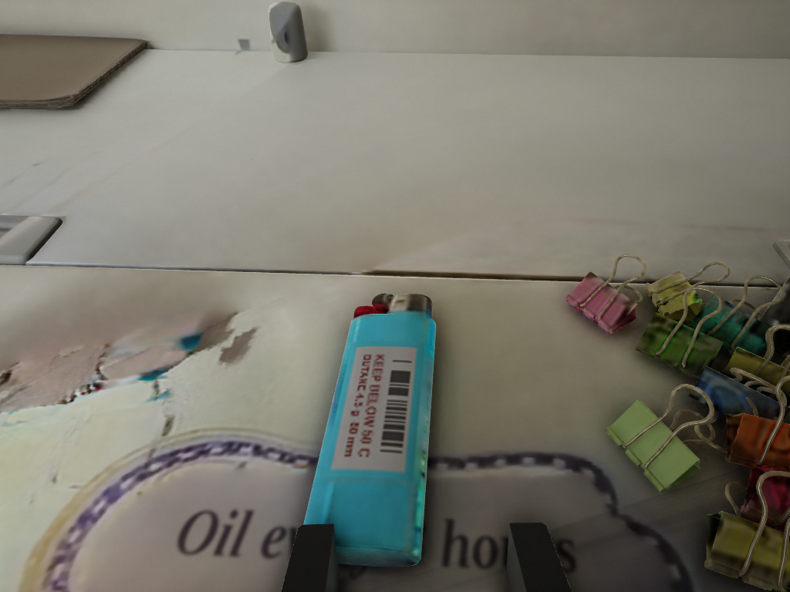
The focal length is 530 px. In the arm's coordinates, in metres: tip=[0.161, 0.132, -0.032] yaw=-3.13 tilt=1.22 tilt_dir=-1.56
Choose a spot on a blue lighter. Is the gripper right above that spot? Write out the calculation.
Blue lighter: at (347, 481)
Going straight down, the gripper lands at: (421, 574)
Gap right in the picture ≈ -0.016 m
Gap up in the picture ≈ 0.015 m
Picture right, in the arm's axes = (cos(yaw), sin(yaw)) = (cos(-3.13), sin(-3.13)) = (-1.000, -0.012)
Picture up, in the arm's axes = (-sin(yaw), cos(yaw)) = (0.012, -1.000)
Move = gap right × picture right + gap up × picture up = -0.016 × (-1.000, -0.012) + 0.015 × (0.012, -1.000) = (0.016, -0.015) m
New position = tip + move = (0.161, 0.132) + (0.016, -0.015) = (0.177, 0.117) m
Length of the move = √(0.016² + (-0.015)²) = 0.022 m
Lined up (within 0.02 m)? 0.022 ≥ 0.02, so no
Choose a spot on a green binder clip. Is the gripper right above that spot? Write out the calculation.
Green binder clip: at (680, 347)
Going straight down, the gripper lands at: (421, 574)
Gap right in the picture ≈ 0.077 m
Gap up in the picture ≈ 0.059 m
Picture right, in the arm's axes = (cos(yaw), sin(yaw)) = (cos(-3.13), sin(-3.13)) = (-1.000, -0.012)
Picture up, in the arm's axes = (-sin(yaw), cos(yaw)) = (0.012, -1.000)
Move = gap right × picture right + gap up × picture up = 0.077 × (-1.000, -0.012) + 0.059 × (0.012, -1.000) = (-0.076, -0.060) m
New position = tip + move = (0.161, 0.132) + (-0.076, -0.060) = (0.085, 0.072) m
Length of the move = √((-0.076)² + (-0.060)²) = 0.097 m
Lined up (within 0.02 m)? 0.097 ≥ 0.02, so no
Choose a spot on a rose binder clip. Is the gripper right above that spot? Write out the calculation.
Rose binder clip: at (617, 310)
Going straight down, the gripper lands at: (421, 574)
Gap right in the picture ≈ 0.063 m
Gap up in the picture ≈ 0.074 m
Picture right, in the arm's axes = (cos(yaw), sin(yaw)) = (cos(-3.13), sin(-3.13)) = (-1.000, -0.012)
Picture up, in the arm's axes = (-sin(yaw), cos(yaw)) = (0.012, -1.000)
Move = gap right × picture right + gap up × picture up = 0.063 × (-1.000, -0.012) + 0.074 × (0.012, -1.000) = (-0.062, -0.075) m
New position = tip + move = (0.161, 0.132) + (-0.062, -0.075) = (0.099, 0.057) m
Length of the move = √((-0.062)² + (-0.075)²) = 0.097 m
Lined up (within 0.02 m)? 0.097 ≥ 0.02, so no
